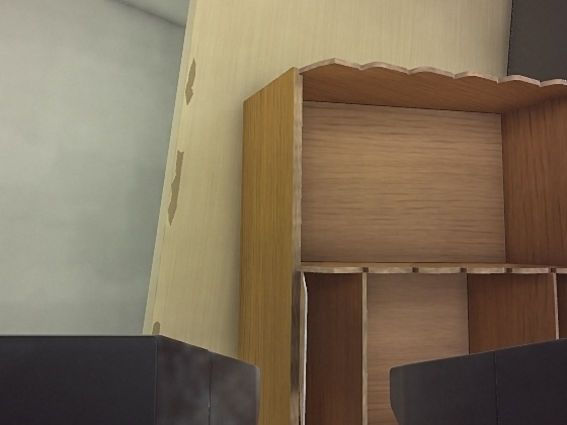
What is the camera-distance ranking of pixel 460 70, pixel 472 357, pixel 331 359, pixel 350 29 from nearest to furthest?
1. pixel 472 357
2. pixel 331 359
3. pixel 350 29
4. pixel 460 70

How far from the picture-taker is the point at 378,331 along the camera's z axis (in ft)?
0.716

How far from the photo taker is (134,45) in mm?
335

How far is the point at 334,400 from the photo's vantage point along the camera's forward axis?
0.186 metres

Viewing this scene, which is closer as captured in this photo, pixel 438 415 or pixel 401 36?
pixel 438 415

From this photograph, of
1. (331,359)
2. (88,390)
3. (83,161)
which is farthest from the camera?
(83,161)

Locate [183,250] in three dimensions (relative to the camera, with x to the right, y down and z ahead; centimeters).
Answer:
(-5.4, 2.0, 21.3)

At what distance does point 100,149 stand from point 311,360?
0.234 meters

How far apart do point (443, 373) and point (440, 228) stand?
0.162 m

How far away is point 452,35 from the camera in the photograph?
34.7 cm

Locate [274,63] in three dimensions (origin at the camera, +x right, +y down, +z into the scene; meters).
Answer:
(-0.005, -0.095, 0.250)

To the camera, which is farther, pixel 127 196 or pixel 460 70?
pixel 460 70

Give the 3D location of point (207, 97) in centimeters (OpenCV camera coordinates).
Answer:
(-4.3, -6.6, 22.5)

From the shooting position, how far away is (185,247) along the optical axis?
21.4cm

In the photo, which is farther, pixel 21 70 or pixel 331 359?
pixel 21 70

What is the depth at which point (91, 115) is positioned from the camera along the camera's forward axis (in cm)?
31.5

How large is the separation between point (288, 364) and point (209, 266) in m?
0.071

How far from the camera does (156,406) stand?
46 millimetres

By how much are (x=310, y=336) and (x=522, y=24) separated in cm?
36.7

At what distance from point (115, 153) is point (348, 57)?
19.8cm

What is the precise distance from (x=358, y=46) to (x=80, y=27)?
0.220 metres

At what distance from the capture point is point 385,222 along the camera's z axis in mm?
224

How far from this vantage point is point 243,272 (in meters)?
0.223
